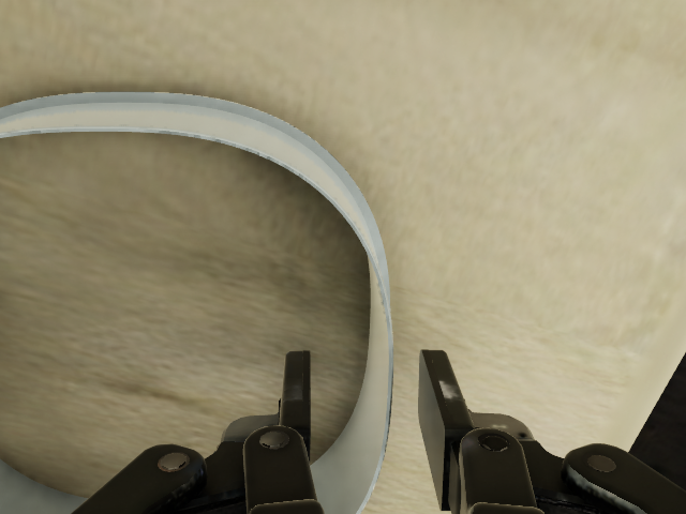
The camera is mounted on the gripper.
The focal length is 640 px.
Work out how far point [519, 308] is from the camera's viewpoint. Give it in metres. 0.196
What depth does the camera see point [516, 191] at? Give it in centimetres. 18.3
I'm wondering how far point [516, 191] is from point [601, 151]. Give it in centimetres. 2.5
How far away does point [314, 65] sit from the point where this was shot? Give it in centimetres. 16.6
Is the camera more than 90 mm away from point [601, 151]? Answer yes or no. yes
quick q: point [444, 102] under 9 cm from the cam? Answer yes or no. no
